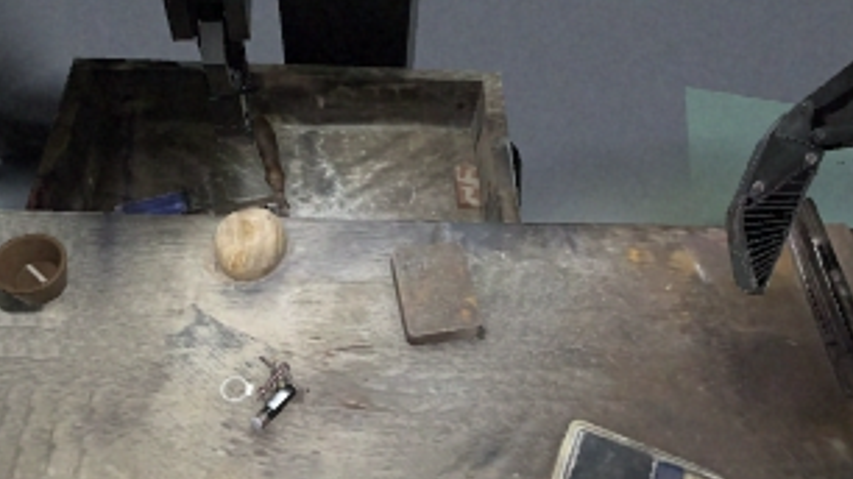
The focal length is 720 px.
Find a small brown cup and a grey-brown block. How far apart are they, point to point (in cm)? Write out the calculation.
Small brown cup: pixel (51, 263), depth ~ 59.1 cm
Grey-brown block: pixel (430, 274), depth ~ 59.2 cm
Gap in the image plane ~ 31.2 cm
Depth gap = 59.2 - 59.1 = 0.1 cm
Straight-line distance = sqrt(gap in the image plane**2 + depth gap**2) = sqrt(31.2**2 + 0.1**2) = 31.2 cm
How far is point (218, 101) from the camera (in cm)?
54.5
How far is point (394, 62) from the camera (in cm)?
83.9
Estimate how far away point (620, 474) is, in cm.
51.3
